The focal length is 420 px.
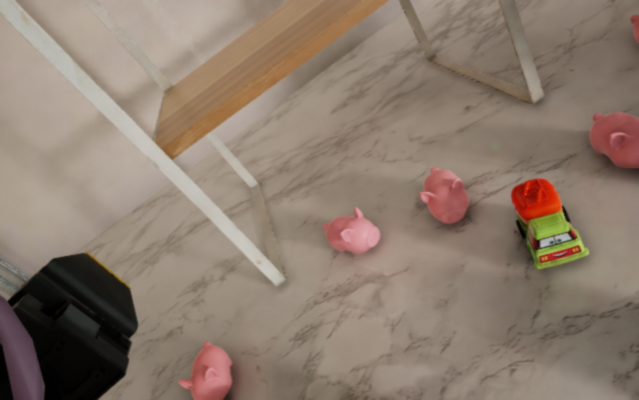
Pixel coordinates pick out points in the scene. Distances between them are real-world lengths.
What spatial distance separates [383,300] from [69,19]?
59.9 cm

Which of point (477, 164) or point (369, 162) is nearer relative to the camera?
point (477, 164)

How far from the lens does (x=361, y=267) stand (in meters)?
0.351

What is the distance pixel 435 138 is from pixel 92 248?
0.616m

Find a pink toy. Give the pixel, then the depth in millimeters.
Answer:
(350, 230), 350 millimeters

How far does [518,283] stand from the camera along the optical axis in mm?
267

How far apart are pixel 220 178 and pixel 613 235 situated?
515mm

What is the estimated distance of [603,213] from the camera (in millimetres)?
269

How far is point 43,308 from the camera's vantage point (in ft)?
0.713

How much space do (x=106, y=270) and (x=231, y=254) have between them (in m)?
0.216

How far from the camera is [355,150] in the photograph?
0.489 metres

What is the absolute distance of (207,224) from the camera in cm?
56.2

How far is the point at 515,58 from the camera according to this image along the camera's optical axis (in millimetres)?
446

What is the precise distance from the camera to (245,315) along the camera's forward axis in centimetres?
38.9

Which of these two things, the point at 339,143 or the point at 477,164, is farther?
the point at 339,143

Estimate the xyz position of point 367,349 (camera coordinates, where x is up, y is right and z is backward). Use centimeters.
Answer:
(-10.3, 3.3, -29.2)

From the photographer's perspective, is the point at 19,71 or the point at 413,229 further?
the point at 19,71

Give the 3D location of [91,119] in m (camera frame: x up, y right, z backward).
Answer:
(0.128, -0.363, -0.674)
